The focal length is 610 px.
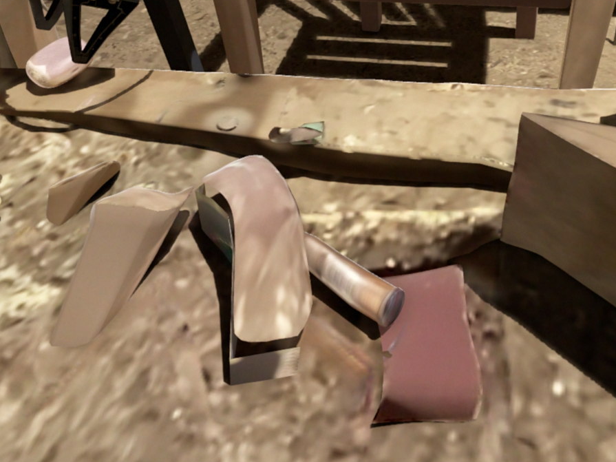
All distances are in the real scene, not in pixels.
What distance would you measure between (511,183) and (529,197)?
0.01 metres

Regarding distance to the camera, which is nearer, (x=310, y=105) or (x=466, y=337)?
(x=466, y=337)

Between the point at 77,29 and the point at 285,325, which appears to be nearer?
the point at 285,325

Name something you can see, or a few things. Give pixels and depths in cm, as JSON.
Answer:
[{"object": "dusty pink rectangular slab", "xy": [436, 350], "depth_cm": 40.6}]

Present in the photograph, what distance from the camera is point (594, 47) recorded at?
76.7 centimetres

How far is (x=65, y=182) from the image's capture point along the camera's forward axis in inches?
19.97

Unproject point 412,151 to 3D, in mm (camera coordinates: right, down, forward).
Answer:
(81, -62, 470)

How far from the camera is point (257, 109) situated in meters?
0.53

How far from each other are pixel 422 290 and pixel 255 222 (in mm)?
128

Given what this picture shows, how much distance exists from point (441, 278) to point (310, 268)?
0.09 meters

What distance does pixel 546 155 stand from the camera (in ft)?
1.18

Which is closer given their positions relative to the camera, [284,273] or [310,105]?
[284,273]

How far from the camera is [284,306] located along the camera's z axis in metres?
0.41

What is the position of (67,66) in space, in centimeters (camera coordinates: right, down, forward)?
(-23.0, -15.8, 58.2)

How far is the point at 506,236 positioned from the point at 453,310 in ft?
0.22

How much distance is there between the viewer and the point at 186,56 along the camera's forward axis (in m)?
1.11

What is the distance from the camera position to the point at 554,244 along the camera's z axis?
405mm

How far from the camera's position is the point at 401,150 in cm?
47.2
